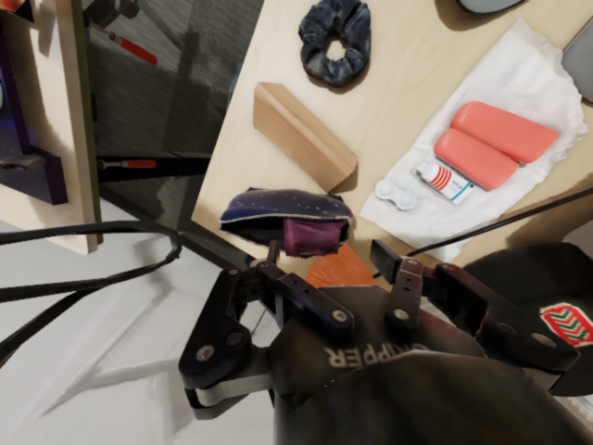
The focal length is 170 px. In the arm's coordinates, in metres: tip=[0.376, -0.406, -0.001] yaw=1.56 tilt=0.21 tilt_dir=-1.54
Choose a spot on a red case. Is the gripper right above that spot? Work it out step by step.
Red case: at (527, 146)
Spot straight below the gripper: (323, 227)
Offset right in the image ~ 0.248 m
Offset up in the image ~ 0.095 m
Image right, in the arm's axes = (cos(yaw), sin(yaw)) = (cos(1.56), sin(1.56)) = (0.011, 1.000)
Image up, in the arm's axes = (-sin(yaw), cos(yaw)) = (-1.000, 0.011)
Move = offset right * image right + offset up * image up = 0.248 * (0.011, 1.000) + 0.095 * (-1.000, 0.011) = (-0.092, 0.249) m
Target = tip + move = (0.376, -0.406) + (-0.092, 0.249) = (0.284, -0.157) m
Length of the move = sqrt((-0.092)**2 + 0.249**2) = 0.265 m
Lined up (within 0.02 m)? 0.265 >= 0.02, so no
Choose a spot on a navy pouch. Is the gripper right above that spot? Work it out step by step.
Navy pouch: at (248, 209)
Spot straight below the gripper: (323, 227)
Offset right in the image ~ -0.090 m
Offset up in the image ~ 0.021 m
Image right, in the arm's axes = (cos(yaw), sin(yaw)) = (cos(1.56), sin(1.56)) = (0.011, 1.000)
Image up, in the arm's axes = (-sin(yaw), cos(yaw)) = (-1.000, 0.011)
Move = offset right * image right + offset up * image up = -0.090 * (0.011, 1.000) + 0.021 * (-1.000, 0.011) = (-0.022, -0.090) m
Target = tip + move = (0.376, -0.406) + (-0.022, -0.090) = (0.354, -0.496) m
Length of the move = sqrt((-0.022)**2 + (-0.090)**2) = 0.093 m
Lined up (within 0.02 m)? 0.093 >= 0.02, so no
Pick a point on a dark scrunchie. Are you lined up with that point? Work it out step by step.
Dark scrunchie: at (359, 43)
Spot straight below the gripper: (323, 227)
Offset right in the image ~ 0.031 m
Offset up in the image ~ 0.215 m
Image right, in the arm's axes = (cos(yaw), sin(yaw)) = (cos(1.56), sin(1.56)) = (0.011, 1.000)
Image up, in the arm's axes = (-sin(yaw), cos(yaw)) = (-1.000, 0.011)
Move = offset right * image right + offset up * image up = 0.031 * (0.011, 1.000) + 0.215 * (-1.000, 0.011) = (-0.215, 0.033) m
Target = tip + move = (0.376, -0.406) + (-0.215, 0.033) = (0.161, -0.373) m
Length of the move = sqrt((-0.215)**2 + 0.033**2) = 0.218 m
Lined up (within 0.02 m)? 0.218 >= 0.02, so no
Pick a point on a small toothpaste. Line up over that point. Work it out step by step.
Small toothpaste: at (453, 192)
Spot straight below the gripper: (323, 227)
Offset right in the image ~ 0.189 m
Offset up in the image ~ 0.033 m
Image right, in the arm's axes = (cos(yaw), sin(yaw)) = (cos(1.56), sin(1.56)) = (0.011, 1.000)
Image up, in the arm's axes = (-sin(yaw), cos(yaw)) = (-1.000, 0.011)
Move = offset right * image right + offset up * image up = 0.189 * (0.011, 1.000) + 0.033 * (-1.000, 0.011) = (-0.031, 0.189) m
Target = tip + move = (0.376, -0.406) + (-0.031, 0.189) = (0.345, -0.217) m
Length of the move = sqrt((-0.031)**2 + 0.189**2) = 0.192 m
Already lined up (within 0.02 m)? 0.192 >= 0.02, so no
